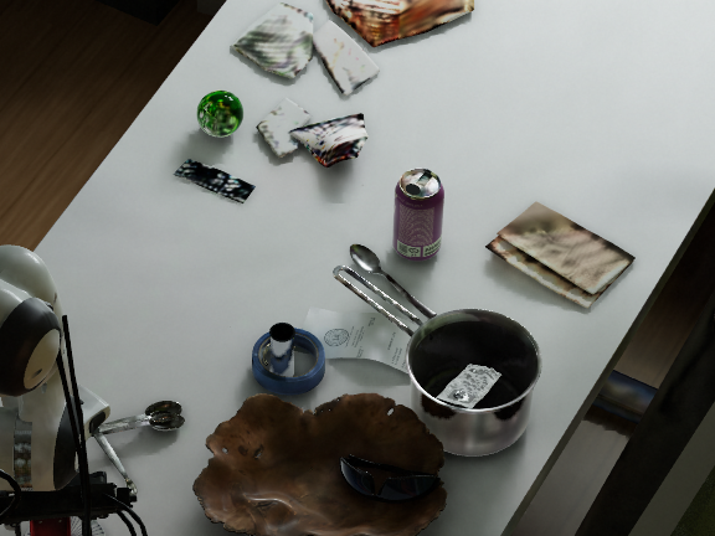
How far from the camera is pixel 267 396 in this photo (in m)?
4.31

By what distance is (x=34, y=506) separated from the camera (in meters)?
3.96

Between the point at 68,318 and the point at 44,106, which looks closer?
the point at 68,318

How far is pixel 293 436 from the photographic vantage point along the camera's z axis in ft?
14.08

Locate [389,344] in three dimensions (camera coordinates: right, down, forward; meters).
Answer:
(0.041, 0.099, 4.421)

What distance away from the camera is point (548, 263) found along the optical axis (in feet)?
14.82

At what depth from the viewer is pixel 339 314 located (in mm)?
4476

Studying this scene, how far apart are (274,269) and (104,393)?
0.31 meters

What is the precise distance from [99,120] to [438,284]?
1376mm

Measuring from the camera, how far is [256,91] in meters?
4.76

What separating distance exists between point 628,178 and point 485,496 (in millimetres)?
603

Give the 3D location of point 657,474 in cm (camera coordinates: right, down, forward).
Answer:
(40.4, 27.9, 458.0)

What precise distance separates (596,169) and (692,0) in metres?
0.38

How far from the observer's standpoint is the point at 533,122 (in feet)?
15.52

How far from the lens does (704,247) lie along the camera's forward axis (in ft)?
18.33

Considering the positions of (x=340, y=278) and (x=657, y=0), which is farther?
(x=657, y=0)

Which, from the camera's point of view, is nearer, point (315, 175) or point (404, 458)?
point (404, 458)
